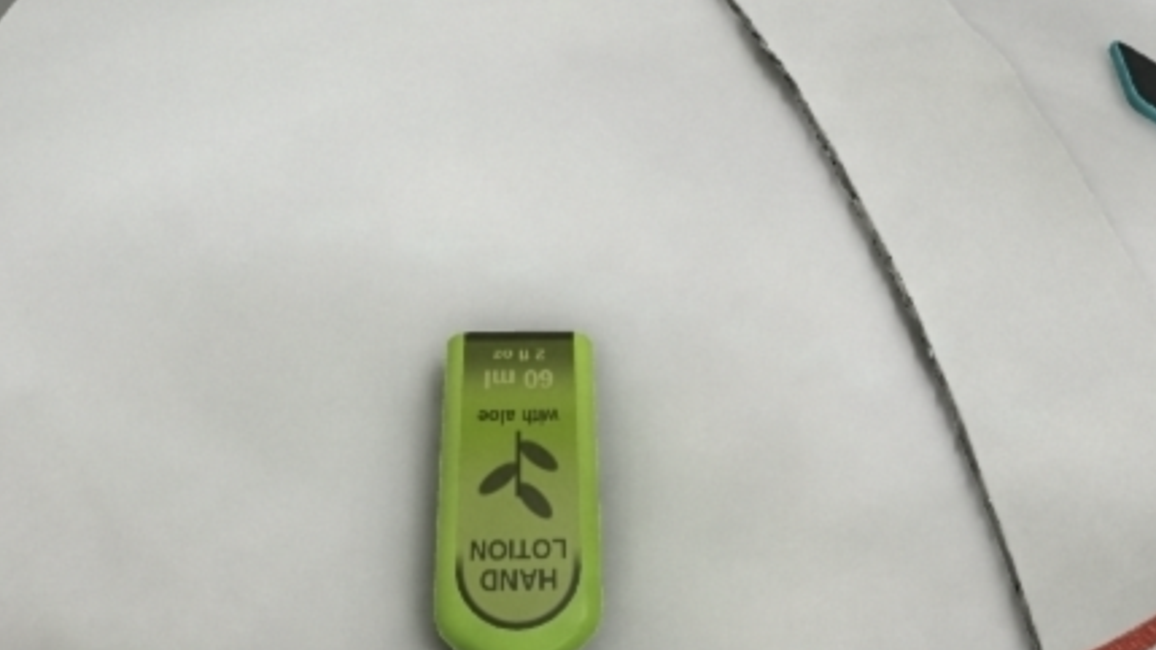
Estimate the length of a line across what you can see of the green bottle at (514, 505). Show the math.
True size ~ 4.1 cm
Opposite edges: (439, 505), (600, 505)
Size in pixels = 600 - 439 = 161 px
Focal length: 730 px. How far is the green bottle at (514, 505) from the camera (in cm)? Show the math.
Distance = focal length * true size / size in pixels = 730 * 4.1 / 161 = 18.6 cm
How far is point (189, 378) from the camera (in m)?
0.22
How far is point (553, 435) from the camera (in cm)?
18.8
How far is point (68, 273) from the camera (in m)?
0.23
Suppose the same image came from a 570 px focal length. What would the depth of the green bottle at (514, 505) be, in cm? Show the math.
Distance = focal length * true size / size in pixels = 570 * 4.1 / 161 = 14.5 cm
